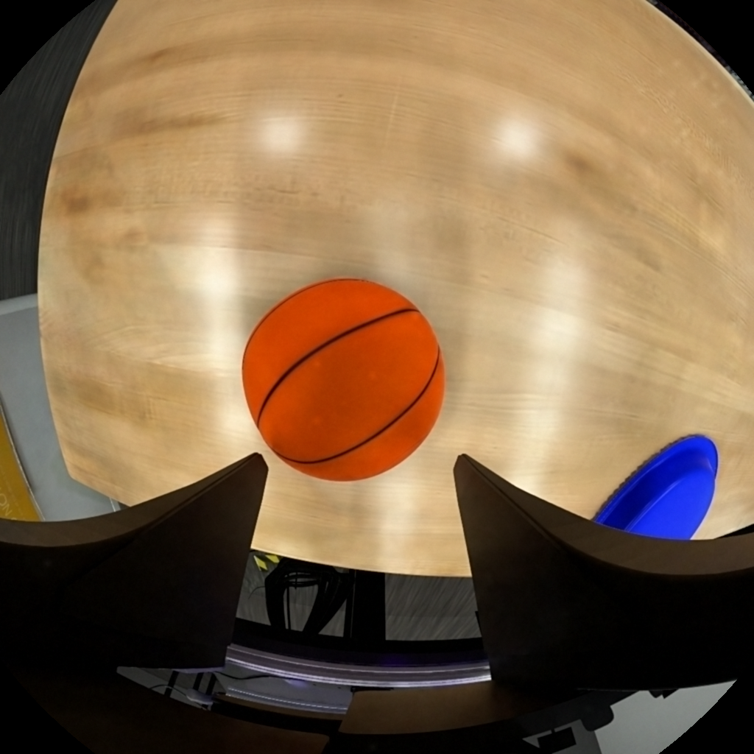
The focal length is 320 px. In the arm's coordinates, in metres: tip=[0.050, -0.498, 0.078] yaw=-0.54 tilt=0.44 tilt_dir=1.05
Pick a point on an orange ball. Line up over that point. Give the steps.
Orange ball: pixel (353, 342)
Spot straight below the gripper: (366, 390)
Gap right in the picture ≈ -0.002 m
Gap up in the picture ≈ 0.043 m
Picture right, in the arm's axes = (cos(yaw), sin(yaw)) = (cos(-0.54), sin(-0.54)) = (0.858, -0.514)
Picture up, in the arm's axes = (-sin(yaw), cos(yaw)) = (0.514, 0.858)
Move = gap right * picture right + gap up * picture up = -0.002 * (0.858, -0.514) + 0.043 * (0.514, 0.858) = (0.020, 0.038) m
Target = tip + move = (0.050, -0.498) + (0.020, 0.038) = (0.070, -0.460) m
Length of the move = sqrt(0.020^2 + 0.038^2) = 0.043 m
Lined up before the move (within 0.02 m)? 0.043 >= 0.02, so no
